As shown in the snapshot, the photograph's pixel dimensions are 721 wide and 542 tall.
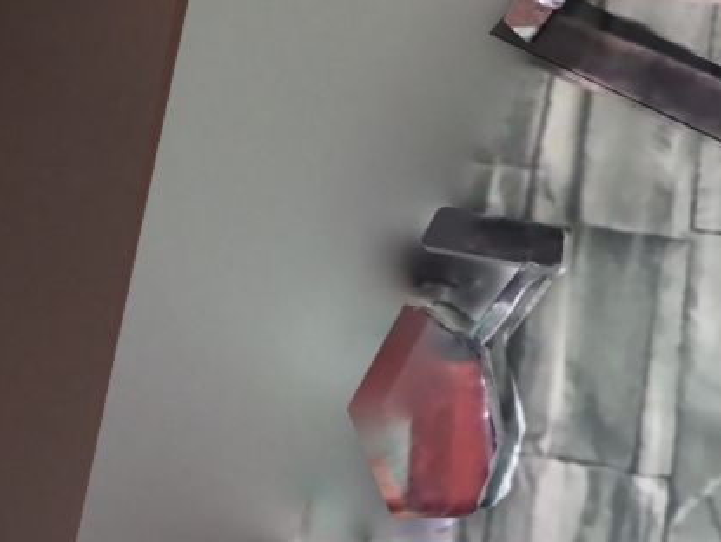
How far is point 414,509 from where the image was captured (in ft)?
1.715

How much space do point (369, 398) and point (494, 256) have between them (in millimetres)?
85

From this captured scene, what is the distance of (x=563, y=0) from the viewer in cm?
58.7

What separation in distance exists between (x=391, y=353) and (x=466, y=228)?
0.070m

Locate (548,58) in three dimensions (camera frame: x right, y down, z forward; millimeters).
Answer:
(86, -98, 586)

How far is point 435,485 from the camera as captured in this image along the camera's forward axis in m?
0.520

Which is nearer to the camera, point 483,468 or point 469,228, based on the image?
point 483,468

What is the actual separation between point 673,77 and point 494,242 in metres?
0.114

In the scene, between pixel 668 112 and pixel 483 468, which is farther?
pixel 668 112

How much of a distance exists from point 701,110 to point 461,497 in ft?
0.671

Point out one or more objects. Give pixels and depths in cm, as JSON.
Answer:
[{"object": "dark metal bar", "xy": [674, 68], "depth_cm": 57.6}]

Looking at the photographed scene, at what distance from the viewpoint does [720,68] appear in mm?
573

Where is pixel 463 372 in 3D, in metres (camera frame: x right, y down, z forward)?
(0.041, 0.041, 0.516)

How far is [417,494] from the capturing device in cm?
52.1

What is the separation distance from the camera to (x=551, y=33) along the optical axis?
0.588m

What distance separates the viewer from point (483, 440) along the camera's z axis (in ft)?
1.688

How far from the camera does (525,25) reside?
58.3 centimetres
